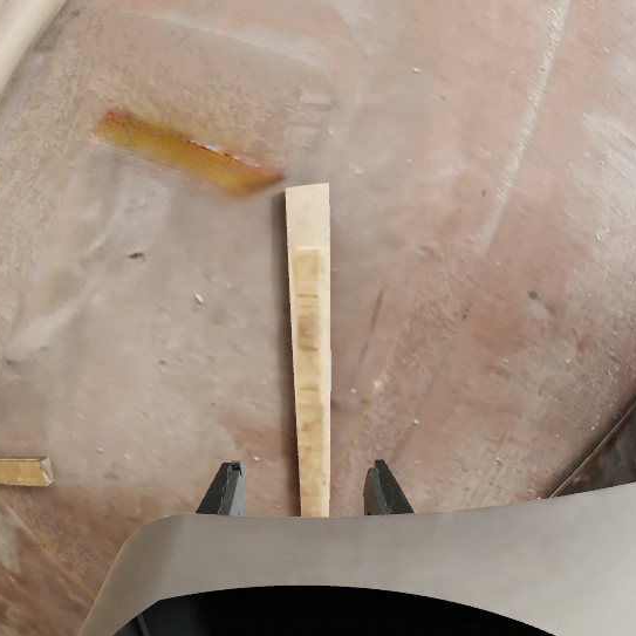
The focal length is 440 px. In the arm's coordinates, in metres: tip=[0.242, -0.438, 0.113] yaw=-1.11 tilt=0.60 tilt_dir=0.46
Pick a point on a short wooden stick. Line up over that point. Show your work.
Short wooden stick: pixel (36, 474)
Spot straight below the gripper: (304, 427)
Gap right in the image ≈ -0.121 m
Gap up in the image ≈ -0.027 m
Image right, in the arm's axes = (cos(yaw), sin(yaw)) = (cos(-1.11), sin(-1.11)) = (0.445, -0.896)
Image up, in the arm's axes = (-sin(yaw), cos(yaw)) = (0.896, 0.445)
Move = gap right × image right + gap up × image up = -0.121 × (0.445, -0.896) + (-0.027) × (0.896, 0.445) = (-0.078, 0.096) m
New position = tip + move = (0.242, -0.438) + (-0.078, 0.096) = (0.164, -0.342) m
Distance to move = √((-0.078)² + 0.096²) = 0.124 m
Lined up already (within 0.02 m)? 0.124 ≥ 0.02, so no
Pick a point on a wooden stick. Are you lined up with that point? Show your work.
Wooden stick: pixel (301, 225)
Spot straight below the gripper: (304, 427)
Gap right in the image ≈ 0.000 m
Gap up in the image ≈ 0.076 m
Image right, in the arm's axes = (cos(yaw), sin(yaw)) = (cos(-1.11), sin(-1.11)) = (0.445, -0.896)
Image up, in the arm's axes = (-sin(yaw), cos(yaw)) = (0.896, 0.445)
Move = gap right × image right + gap up × image up = 0.000 × (0.445, -0.896) + 0.076 × (0.896, 0.445) = (0.068, 0.034) m
New position = tip + move = (0.242, -0.438) + (0.068, 0.034) = (0.310, -0.404) m
Distance to move = √(0.068² + 0.034²) = 0.076 m
Lined up (within 0.02 m)? 0.076 ≥ 0.02, so no
